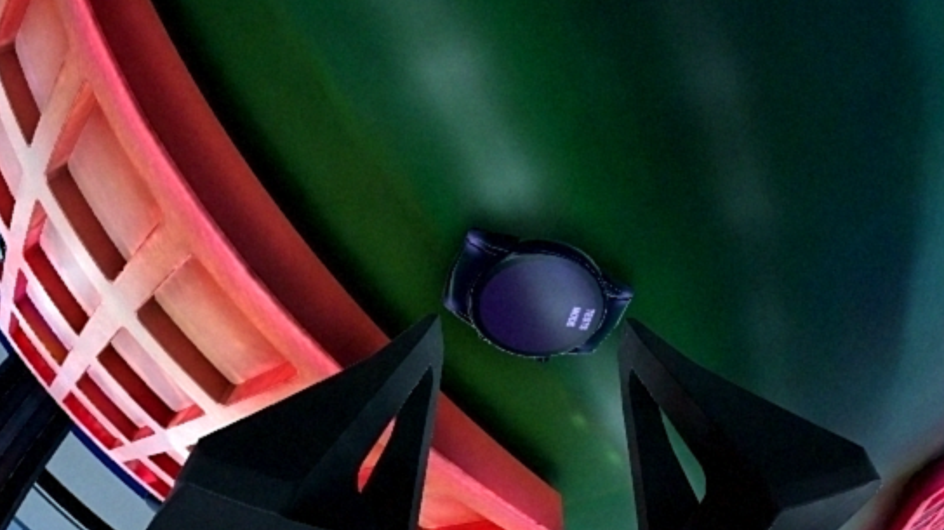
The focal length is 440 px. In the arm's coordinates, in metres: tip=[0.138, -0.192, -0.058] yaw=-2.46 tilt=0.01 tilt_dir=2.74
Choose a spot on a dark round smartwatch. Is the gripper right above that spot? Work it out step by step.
Dark round smartwatch: pixel (558, 301)
Going straight down, the gripper lands at: (531, 310)
Error right in the image ≈ 0.008 m
Error up in the image ≈ 0.004 m
Image right, in the arm's axes = (cos(yaw), sin(yaw)) = (cos(-2.46), sin(-2.46)) = (-0.777, -0.630)
Image up, in the arm's axes = (-sin(yaw), cos(yaw)) = (0.630, -0.777)
Move = error right × image right + error up × image up = 0.008 × (-0.777, -0.630) + 0.004 × (0.630, -0.777) = (-0.004, -0.008) m
Goal = tip + move = (0.138, -0.192) + (-0.004, -0.008) = (0.134, -0.200) m
Length of the move = √((-0.004)² + (-0.008)²) = 0.009 m
Lined up (within 0.02 m)? 0.009 < 0.02, so yes
